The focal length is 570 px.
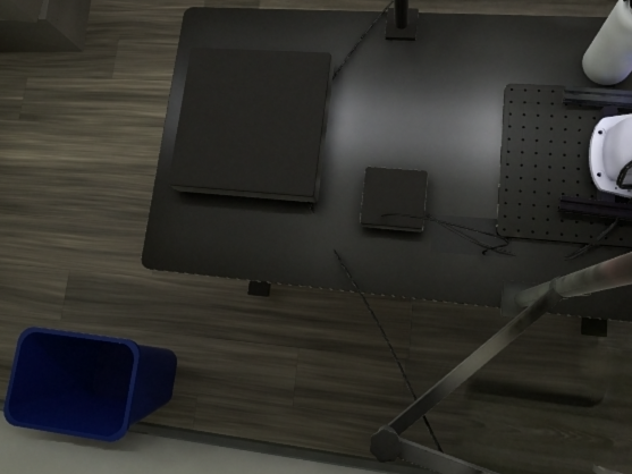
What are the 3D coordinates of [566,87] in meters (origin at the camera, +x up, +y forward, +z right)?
(0.281, 1.072, 0.472)

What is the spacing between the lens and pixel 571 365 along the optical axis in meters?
1.765

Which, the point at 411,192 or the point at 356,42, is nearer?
the point at 411,192

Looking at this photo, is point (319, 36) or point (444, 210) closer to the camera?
point (444, 210)

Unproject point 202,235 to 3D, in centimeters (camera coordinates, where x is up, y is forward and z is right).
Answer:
(0.4, 117.4, -23.2)

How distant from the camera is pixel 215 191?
1.147 m

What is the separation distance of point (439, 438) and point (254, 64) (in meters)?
1.264

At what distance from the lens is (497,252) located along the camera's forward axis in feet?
3.539

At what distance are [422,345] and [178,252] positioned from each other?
962 mm

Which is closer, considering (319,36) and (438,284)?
(438,284)

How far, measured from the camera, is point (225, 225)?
117.0cm

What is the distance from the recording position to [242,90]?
115.3cm

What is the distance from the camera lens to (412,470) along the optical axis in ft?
5.755

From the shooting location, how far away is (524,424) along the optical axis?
5.769 ft

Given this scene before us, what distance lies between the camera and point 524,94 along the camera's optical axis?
110.8cm

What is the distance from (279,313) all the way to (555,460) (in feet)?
3.118

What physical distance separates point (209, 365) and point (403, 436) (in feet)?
2.194

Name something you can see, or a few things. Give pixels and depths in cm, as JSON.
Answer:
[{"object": "dark flat box", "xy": [267, 107], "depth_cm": 113.8}, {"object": "white bottle", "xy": [605, 61], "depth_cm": 102.3}]
